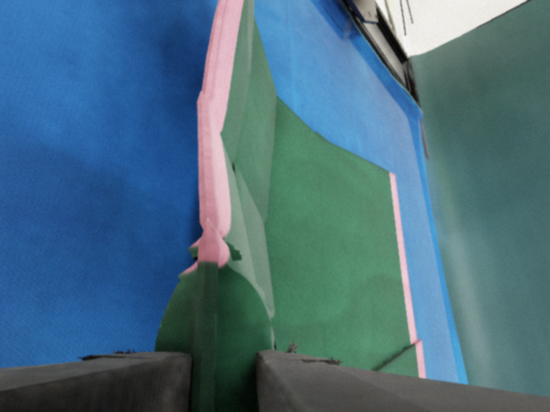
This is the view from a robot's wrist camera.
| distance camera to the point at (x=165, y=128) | 0.201 m. |
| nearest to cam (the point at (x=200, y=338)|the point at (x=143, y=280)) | The point at (x=200, y=338). |
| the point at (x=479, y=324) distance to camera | 0.550 m. |
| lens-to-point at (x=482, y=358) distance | 0.532 m. |
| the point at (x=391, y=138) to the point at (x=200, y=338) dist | 0.592 m. |
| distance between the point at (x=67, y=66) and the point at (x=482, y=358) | 0.685 m. |
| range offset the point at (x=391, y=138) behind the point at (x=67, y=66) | 0.418 m. |
